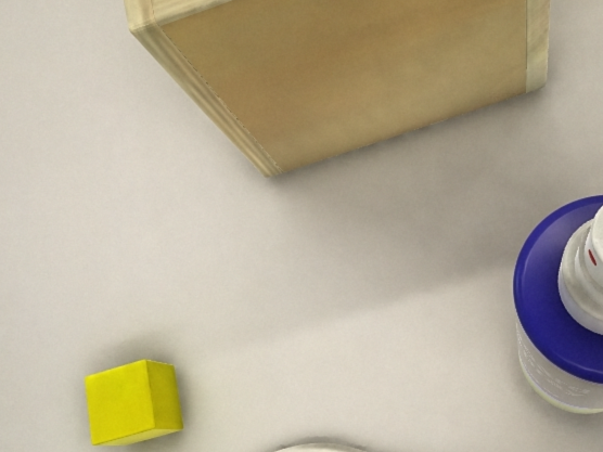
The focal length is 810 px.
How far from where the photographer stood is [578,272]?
7.15 inches

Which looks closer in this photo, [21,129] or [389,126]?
[389,126]

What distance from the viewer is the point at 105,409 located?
351 millimetres

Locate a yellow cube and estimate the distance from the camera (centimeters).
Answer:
(153, 404), 34.7 centimeters

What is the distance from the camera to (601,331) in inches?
7.69

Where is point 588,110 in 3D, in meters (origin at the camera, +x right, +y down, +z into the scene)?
(0.130, -0.052, 0.361)

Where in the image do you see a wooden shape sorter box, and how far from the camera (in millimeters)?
[329,70], 311 millimeters

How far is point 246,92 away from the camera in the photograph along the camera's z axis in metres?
0.313

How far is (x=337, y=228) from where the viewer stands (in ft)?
1.238

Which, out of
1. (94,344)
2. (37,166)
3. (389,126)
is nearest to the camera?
(389,126)

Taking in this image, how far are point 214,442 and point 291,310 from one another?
0.068 meters

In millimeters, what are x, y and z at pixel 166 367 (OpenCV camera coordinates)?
(-61, 64, 370)

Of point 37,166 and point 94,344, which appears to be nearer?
point 94,344

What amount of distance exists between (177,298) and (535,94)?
192 millimetres

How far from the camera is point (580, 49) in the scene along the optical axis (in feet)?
1.213

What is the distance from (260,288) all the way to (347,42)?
0.132 m

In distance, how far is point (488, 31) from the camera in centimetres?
31.1

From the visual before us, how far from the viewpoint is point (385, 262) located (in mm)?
367

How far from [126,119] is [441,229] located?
6.84 inches
